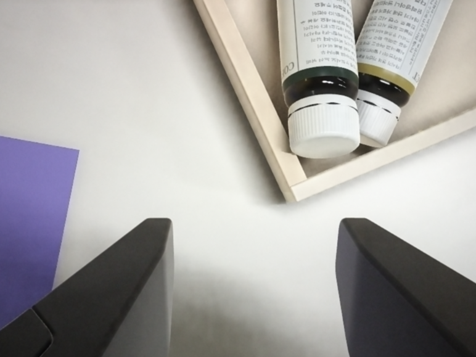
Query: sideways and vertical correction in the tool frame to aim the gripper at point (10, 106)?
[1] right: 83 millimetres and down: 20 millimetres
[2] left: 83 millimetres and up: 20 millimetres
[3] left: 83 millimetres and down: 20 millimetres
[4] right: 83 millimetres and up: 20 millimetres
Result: [3]
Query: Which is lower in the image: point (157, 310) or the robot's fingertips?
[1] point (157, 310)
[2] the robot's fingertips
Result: [1]
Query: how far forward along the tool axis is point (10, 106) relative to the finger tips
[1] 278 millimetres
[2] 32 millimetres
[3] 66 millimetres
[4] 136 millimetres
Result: [4]
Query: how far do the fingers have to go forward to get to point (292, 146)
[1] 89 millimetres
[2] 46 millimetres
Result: [1]
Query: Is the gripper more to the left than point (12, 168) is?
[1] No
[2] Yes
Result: [1]
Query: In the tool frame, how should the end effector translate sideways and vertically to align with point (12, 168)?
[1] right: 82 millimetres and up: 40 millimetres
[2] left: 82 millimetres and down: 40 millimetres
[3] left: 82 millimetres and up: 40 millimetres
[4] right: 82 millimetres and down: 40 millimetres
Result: [2]
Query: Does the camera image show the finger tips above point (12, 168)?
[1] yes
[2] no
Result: [2]
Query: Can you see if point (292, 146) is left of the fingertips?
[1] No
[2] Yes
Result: [1]
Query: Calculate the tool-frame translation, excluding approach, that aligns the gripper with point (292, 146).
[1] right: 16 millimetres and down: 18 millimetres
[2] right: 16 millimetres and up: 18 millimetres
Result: [1]
